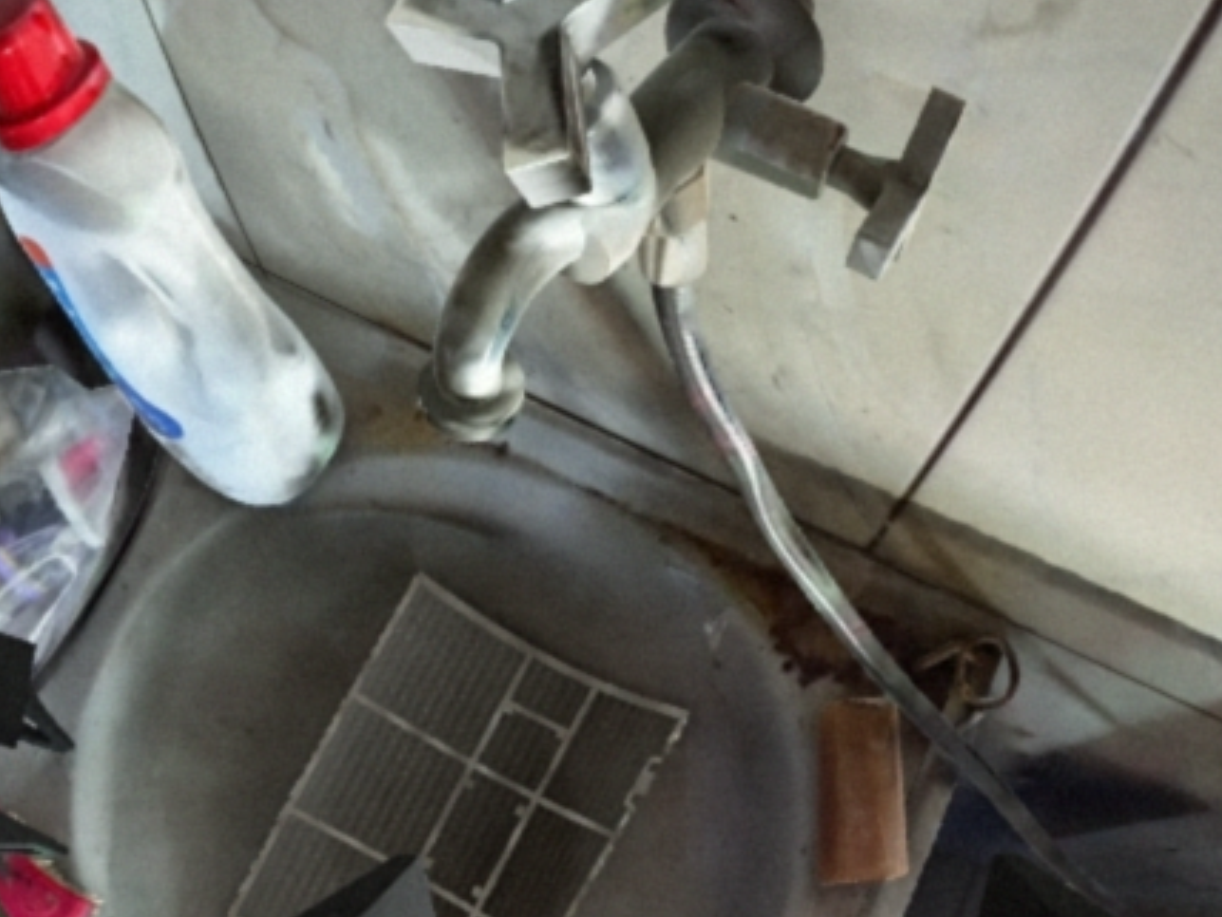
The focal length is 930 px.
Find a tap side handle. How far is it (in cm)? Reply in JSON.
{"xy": [898, 197], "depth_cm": 22.2}
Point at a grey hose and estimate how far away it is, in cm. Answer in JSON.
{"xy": [679, 308], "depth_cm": 30.8}
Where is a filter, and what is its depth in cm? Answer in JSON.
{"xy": [528, 750], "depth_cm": 63.9}
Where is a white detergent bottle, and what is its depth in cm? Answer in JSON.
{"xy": [175, 360], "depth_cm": 45.1}
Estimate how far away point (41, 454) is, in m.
0.49
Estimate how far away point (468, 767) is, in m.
0.63
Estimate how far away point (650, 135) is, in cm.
21.2
